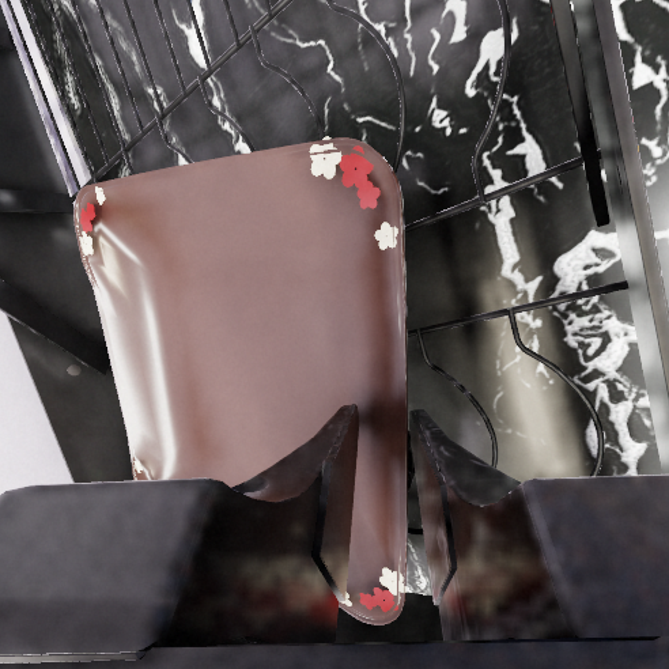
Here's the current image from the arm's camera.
sideways alignment to the black rack at [27, 261] = Left 0.199 m
remaining stroke from the jaw tips to the black rack at [27, 261] = 0.101 m
